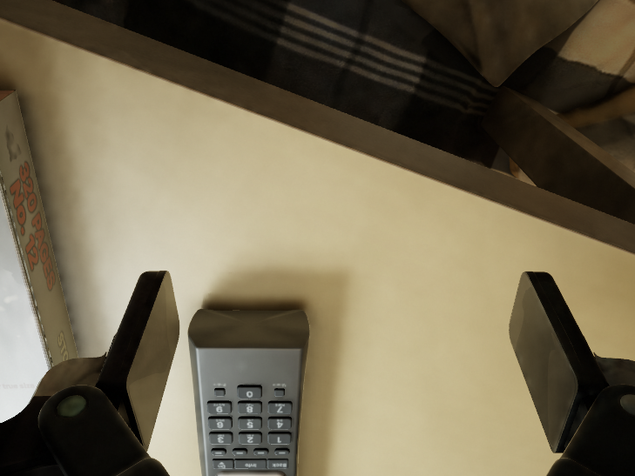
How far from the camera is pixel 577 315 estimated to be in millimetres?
275

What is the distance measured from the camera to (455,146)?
0.674m

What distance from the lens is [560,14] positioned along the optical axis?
58.1 centimetres

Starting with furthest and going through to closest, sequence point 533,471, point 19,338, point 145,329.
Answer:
point 533,471, point 19,338, point 145,329

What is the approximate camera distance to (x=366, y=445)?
31.0 centimetres

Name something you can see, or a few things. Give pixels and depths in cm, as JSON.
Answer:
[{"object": "remote control", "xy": [260, 357], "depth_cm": 24.7}]

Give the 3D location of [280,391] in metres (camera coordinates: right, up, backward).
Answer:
(-0.016, -0.066, -0.256)

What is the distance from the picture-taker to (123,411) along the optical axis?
4.51 inches

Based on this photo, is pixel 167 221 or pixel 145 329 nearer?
pixel 145 329

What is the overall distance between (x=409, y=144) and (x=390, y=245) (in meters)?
0.051

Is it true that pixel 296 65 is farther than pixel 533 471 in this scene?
Yes

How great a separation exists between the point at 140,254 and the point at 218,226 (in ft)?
0.118

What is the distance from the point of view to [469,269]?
0.261 m

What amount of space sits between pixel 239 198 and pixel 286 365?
0.240 ft

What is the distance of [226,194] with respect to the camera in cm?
23.9

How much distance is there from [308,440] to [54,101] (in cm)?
20.1

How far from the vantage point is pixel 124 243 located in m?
0.248

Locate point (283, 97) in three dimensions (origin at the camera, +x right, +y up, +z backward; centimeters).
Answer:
(-1.5, 6.1, -25.6)
